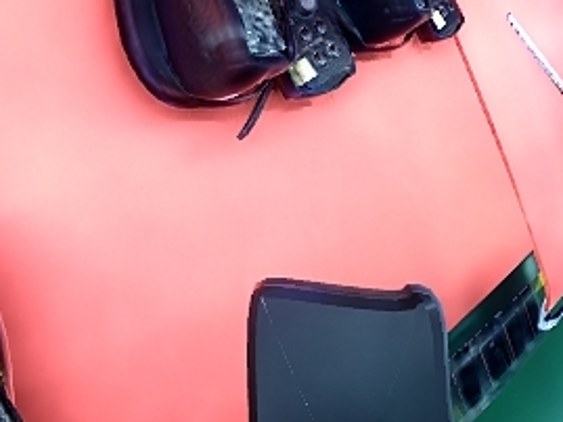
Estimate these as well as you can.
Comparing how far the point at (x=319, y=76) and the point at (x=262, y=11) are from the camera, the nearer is the point at (x=262, y=11).
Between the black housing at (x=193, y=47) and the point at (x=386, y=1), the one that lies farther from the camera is the point at (x=386, y=1).
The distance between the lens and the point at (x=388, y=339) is 89 millimetres.
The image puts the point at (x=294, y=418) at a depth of 90 millimetres.
